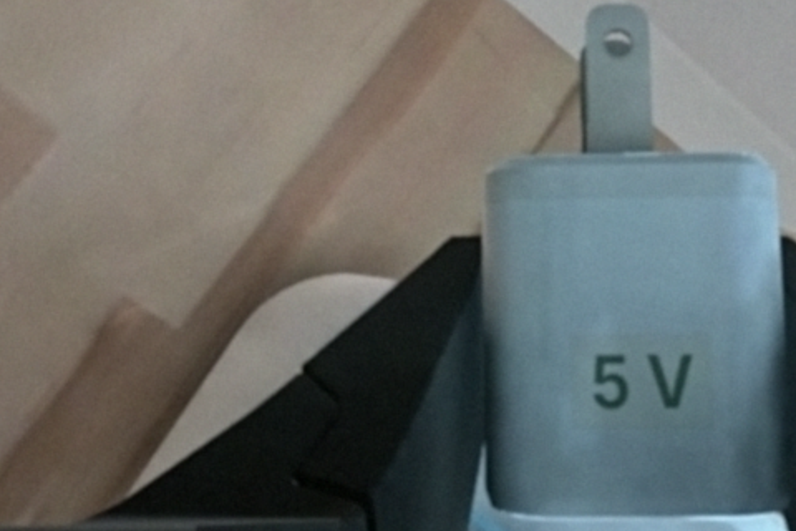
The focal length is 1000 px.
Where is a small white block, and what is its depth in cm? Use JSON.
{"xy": [632, 350], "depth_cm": 8.5}
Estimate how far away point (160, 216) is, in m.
0.211
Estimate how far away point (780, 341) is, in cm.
8.8
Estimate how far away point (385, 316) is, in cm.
9.0
